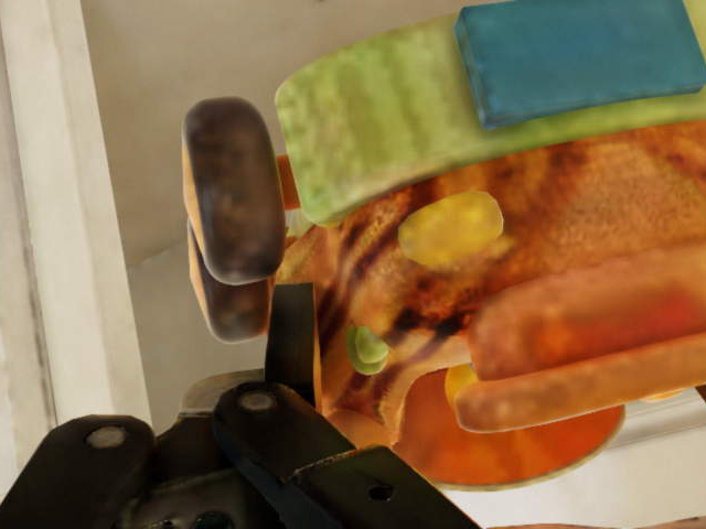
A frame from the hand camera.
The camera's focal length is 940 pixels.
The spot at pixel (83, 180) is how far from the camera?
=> 47.5 centimeters
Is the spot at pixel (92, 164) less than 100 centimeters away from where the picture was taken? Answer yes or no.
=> yes
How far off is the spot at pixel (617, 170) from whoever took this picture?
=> 12.1 centimeters
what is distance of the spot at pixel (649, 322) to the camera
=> 12.0 centimeters
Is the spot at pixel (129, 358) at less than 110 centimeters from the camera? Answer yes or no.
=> yes
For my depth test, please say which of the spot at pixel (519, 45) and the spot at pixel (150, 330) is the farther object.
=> the spot at pixel (150, 330)
